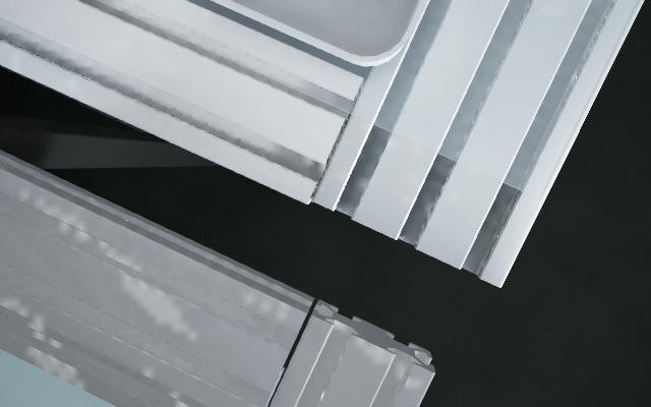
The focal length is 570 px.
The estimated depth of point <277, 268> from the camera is one hundred three centimetres.
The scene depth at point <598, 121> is ninety-six centimetres.
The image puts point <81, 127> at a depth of forty-eight centimetres.
